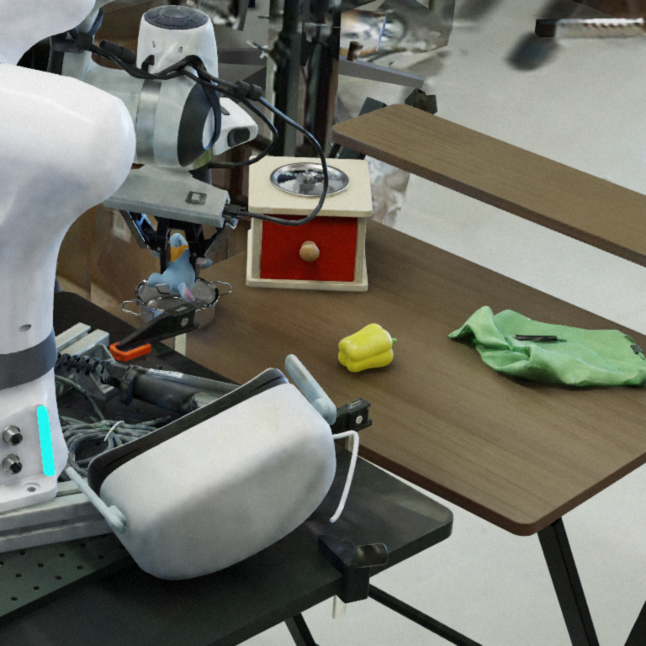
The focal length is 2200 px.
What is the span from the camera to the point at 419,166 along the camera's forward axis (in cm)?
272.1

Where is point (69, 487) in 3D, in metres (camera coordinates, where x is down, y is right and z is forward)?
(0.151, -0.233, 2.018)

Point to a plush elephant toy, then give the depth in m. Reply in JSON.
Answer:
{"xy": [181, 282], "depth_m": 2.534}

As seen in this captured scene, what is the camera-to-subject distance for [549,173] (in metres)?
2.73

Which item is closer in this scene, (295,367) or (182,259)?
(295,367)

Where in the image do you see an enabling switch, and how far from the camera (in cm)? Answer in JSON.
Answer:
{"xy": [134, 385], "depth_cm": 218.1}

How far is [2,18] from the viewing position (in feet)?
6.14

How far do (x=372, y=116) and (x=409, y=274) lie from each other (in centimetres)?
24.1

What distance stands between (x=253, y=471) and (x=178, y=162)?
0.49m

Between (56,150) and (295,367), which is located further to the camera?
(295,367)

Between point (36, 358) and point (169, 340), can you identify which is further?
point (169, 340)

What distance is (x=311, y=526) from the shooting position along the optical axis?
208.1 centimetres

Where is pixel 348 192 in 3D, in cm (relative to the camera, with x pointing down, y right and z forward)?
(-15.9, 3.1, 267.6)

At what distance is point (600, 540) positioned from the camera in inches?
138.52

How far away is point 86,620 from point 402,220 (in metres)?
2.67

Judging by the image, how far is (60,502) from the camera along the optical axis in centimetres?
199.5

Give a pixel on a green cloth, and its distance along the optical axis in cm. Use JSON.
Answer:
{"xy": [605, 354], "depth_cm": 257.0}

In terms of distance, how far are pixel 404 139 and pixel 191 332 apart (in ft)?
1.38

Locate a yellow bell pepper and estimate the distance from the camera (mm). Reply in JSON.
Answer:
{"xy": [357, 350], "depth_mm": 2487}

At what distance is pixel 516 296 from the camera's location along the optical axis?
270.6 centimetres

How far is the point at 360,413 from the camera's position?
7.215 ft

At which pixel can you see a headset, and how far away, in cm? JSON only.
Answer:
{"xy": [229, 487], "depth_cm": 191.0}
